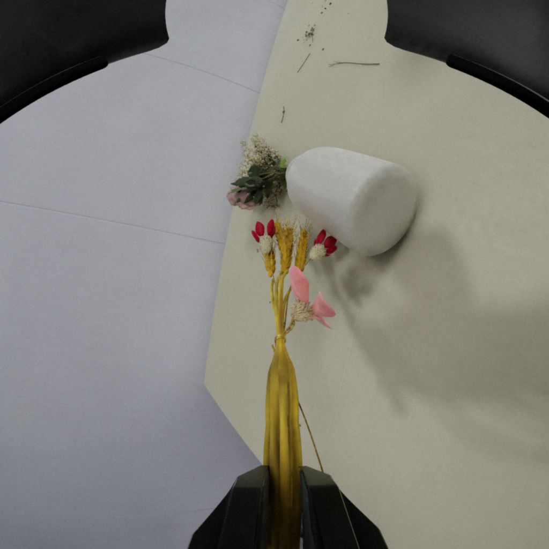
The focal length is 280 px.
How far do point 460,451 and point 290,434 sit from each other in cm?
15.5

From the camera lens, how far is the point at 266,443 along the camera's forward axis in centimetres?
8.8

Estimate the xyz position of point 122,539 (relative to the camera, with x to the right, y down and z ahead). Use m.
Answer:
(-0.483, 0.841, 0.487)

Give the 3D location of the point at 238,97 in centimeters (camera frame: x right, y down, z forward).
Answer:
(-8.9, -43.4, 57.9)

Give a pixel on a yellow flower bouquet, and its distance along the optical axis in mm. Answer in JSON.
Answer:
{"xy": [281, 474], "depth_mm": 74}

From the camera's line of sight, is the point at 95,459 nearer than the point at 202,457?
Yes

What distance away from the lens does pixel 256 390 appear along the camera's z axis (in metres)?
0.393

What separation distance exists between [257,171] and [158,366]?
455 mm

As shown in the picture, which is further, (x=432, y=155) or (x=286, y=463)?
(x=432, y=155)

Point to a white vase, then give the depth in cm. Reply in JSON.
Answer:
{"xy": [329, 180], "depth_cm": 20.0}

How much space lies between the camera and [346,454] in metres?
0.227

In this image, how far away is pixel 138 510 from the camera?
1.710ft

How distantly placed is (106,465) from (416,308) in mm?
754

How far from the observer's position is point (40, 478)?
0.383 meters

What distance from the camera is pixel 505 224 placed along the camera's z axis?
5.62 inches

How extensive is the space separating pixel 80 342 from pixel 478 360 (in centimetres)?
62.9

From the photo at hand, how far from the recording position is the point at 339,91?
32.4 centimetres

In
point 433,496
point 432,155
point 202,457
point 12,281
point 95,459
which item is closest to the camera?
point 433,496

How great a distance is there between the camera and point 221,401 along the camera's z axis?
0.499 meters
